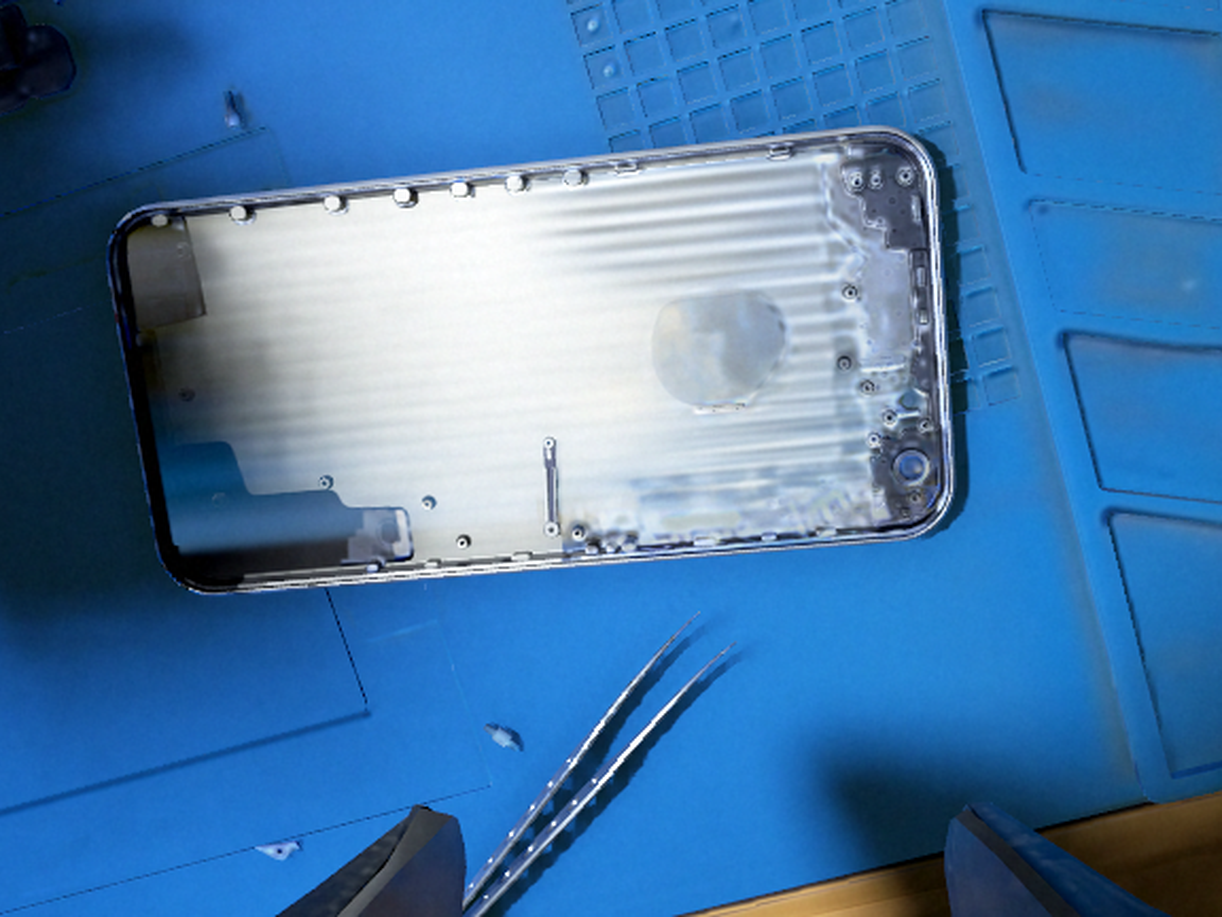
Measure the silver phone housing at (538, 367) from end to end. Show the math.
Actual span ≈ 15.9 cm
Edge pixels: (131, 408), (945, 327)
Span in the image = √((945 − 131)² + (408 − 327)²) = 818 px
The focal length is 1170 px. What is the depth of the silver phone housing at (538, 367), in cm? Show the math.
Depth = focal length × actual span / span in the image = 1170 × 15.9 / 818 = 22.7 cm
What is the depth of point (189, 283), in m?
0.227
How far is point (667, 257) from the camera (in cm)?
22.1
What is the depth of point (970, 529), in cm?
22.8
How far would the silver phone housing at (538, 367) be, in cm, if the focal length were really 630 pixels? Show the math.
Depth = focal length × actual span / span in the image = 630 × 15.9 / 818 = 12.2 cm
